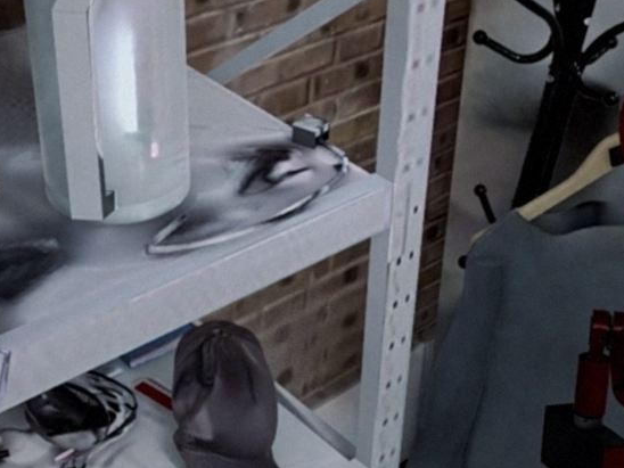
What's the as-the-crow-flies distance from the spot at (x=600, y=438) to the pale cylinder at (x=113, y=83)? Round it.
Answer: 0.8 meters
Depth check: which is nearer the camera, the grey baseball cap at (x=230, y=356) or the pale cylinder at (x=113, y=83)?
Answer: the pale cylinder
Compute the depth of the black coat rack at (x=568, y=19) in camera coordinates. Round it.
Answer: 1.7 meters
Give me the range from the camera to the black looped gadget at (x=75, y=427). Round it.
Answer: 1.5 meters
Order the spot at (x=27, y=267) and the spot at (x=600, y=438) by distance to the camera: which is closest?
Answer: the spot at (x=27, y=267)
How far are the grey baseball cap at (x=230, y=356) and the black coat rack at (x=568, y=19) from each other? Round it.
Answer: 0.7 meters
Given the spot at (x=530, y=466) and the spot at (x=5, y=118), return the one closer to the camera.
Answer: the spot at (x=5, y=118)
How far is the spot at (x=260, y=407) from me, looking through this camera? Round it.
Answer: 1.4 meters
